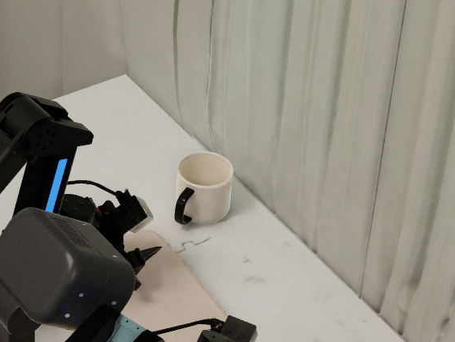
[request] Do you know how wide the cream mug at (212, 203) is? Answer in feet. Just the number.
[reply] 0.3
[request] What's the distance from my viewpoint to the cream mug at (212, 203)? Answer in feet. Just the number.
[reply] 9.6
